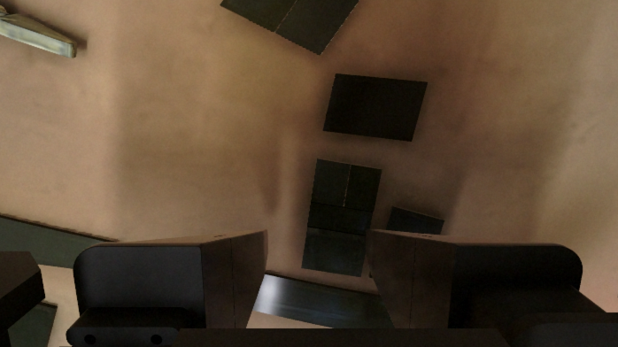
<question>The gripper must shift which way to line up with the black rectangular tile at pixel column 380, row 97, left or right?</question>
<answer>right</answer>
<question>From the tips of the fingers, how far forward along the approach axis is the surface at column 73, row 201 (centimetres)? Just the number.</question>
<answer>1.8</answer>
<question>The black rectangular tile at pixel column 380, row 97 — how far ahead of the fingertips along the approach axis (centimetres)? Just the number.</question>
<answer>1.5</answer>
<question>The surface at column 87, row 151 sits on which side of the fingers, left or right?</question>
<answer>left</answer>
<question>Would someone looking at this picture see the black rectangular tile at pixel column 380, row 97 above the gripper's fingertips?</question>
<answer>yes</answer>
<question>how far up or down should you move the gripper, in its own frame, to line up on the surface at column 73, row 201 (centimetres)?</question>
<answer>1.0 up</answer>
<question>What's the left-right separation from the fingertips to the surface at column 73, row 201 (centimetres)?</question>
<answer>11.2 left</answer>
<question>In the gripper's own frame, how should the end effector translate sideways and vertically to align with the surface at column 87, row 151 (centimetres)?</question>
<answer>10.2 left, then 3.3 up</answer>
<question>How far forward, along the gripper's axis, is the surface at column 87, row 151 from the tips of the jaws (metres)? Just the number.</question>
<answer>0.018</answer>
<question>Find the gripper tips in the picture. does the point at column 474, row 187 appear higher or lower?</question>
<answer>higher</answer>
